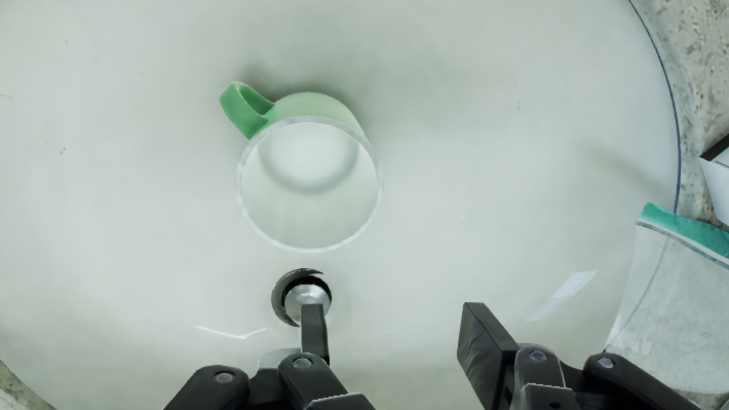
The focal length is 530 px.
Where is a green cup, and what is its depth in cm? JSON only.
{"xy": [284, 164], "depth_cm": 34.4}
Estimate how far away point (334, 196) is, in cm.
33.2
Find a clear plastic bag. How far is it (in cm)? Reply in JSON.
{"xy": [687, 266], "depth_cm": 22.9}
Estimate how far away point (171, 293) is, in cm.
39.4
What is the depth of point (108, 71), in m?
0.302
